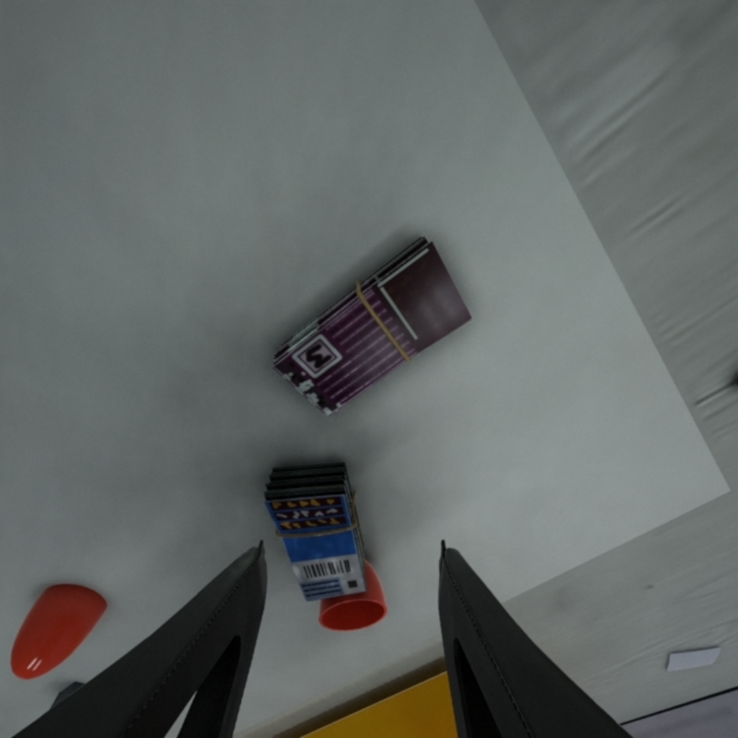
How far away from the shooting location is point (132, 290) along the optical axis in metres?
0.095

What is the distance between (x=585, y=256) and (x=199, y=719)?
146mm

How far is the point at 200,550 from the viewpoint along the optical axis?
0.144 m

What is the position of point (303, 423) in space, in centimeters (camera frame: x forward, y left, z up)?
(11.8, 2.3, -1.9)

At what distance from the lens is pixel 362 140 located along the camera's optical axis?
0.083m

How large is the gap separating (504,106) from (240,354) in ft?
0.319

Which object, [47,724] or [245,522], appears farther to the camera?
[245,522]

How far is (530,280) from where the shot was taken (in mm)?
101

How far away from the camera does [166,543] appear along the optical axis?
0.141 meters

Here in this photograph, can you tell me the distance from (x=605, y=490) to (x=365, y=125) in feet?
0.528

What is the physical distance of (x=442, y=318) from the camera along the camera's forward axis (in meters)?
0.088

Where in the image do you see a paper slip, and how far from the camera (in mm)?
(686,659), 211 mm

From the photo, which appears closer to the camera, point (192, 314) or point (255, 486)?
point (192, 314)

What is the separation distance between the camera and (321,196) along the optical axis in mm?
88

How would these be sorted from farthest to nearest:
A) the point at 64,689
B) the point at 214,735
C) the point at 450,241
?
the point at 64,689 > the point at 450,241 > the point at 214,735

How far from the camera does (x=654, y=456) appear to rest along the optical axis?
0.135m

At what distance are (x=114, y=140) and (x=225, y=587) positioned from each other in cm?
10.6

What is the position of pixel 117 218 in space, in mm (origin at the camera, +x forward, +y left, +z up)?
(87, 65, 39)
